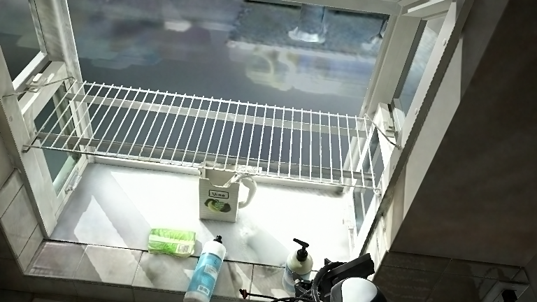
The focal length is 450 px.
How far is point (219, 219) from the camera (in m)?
1.334
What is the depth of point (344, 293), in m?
0.779
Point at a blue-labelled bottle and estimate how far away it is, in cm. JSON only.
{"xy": [215, 251], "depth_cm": 119.1}
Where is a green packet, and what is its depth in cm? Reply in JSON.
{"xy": [168, 239], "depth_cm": 125.2}
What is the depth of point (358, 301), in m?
0.758
